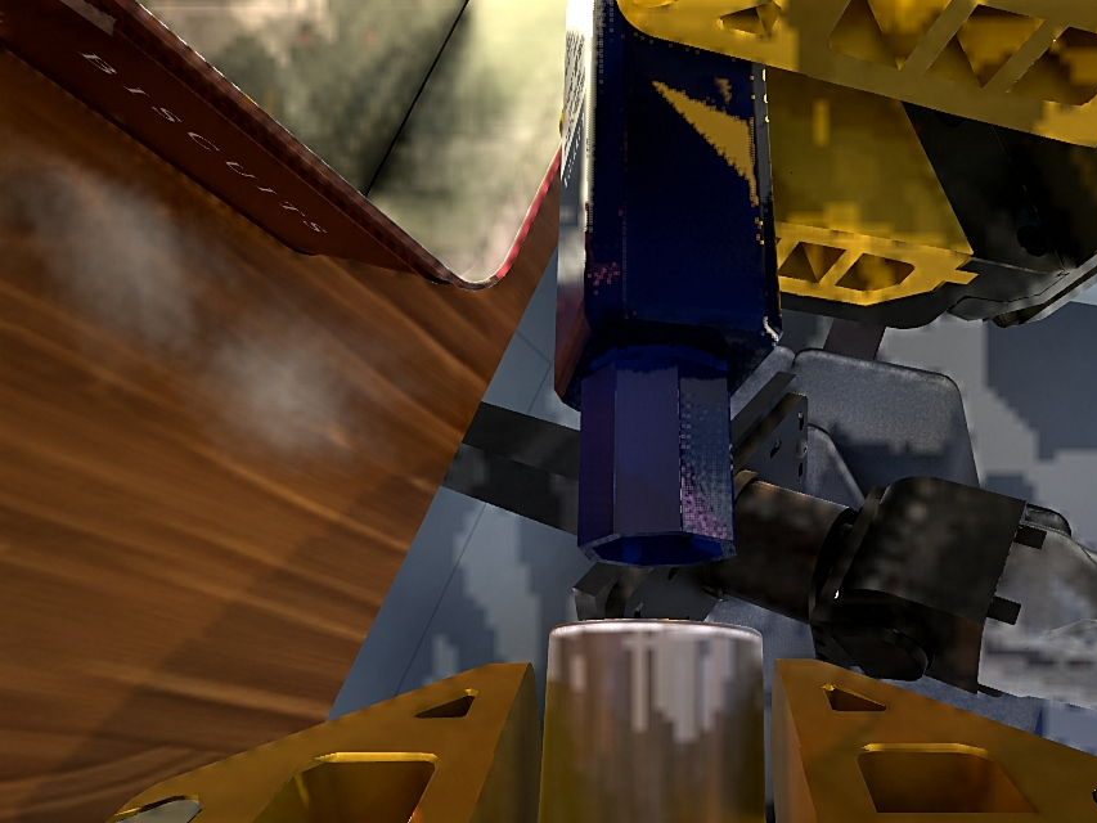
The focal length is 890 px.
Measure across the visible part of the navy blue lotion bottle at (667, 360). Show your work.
Real size ≈ 5.8 cm
Edges: (660, 566), (678, 42)
Apparent size = √((678 − 660)² + (566 − 42)²) = 524 px
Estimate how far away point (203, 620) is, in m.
0.230
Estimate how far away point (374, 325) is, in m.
0.256
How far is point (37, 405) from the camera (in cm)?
18.4
